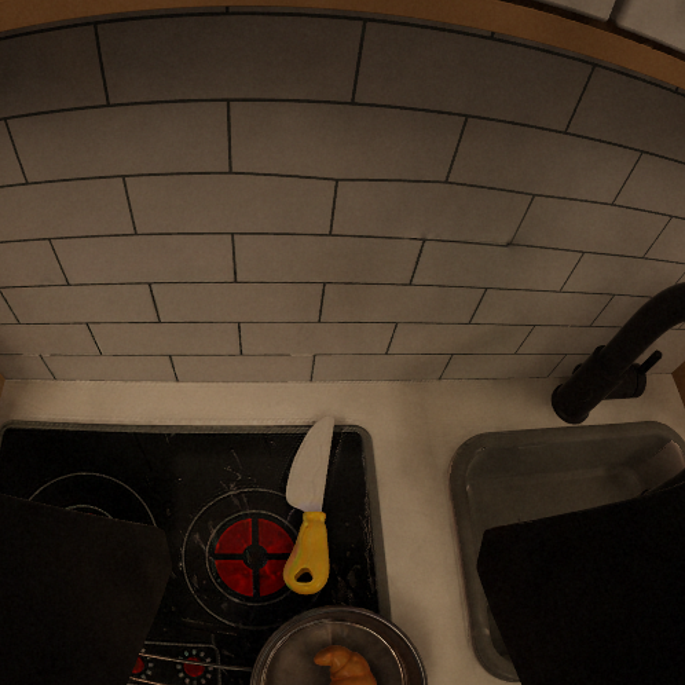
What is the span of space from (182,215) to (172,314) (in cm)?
8.0

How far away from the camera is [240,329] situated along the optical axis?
1.009ft

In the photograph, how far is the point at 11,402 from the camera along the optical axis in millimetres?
323

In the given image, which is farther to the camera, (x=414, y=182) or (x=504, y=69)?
(x=414, y=182)

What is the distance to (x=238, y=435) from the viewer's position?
13.10 inches

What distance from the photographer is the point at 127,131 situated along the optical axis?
183 millimetres

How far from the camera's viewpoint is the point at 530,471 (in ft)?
1.33

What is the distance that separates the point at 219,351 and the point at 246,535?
12.2 centimetres

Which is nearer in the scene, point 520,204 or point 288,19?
point 288,19

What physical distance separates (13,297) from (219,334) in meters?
0.14

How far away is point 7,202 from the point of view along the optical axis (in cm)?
20.1

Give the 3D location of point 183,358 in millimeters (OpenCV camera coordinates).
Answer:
(-108, 11, 329)

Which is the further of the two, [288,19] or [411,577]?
[411,577]

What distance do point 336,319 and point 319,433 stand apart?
8.3 cm

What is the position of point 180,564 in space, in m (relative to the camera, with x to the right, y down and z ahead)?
(-0.099, 0.138, 0.278)

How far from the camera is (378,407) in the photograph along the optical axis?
14.30 inches

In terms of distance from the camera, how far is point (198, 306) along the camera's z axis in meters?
0.28
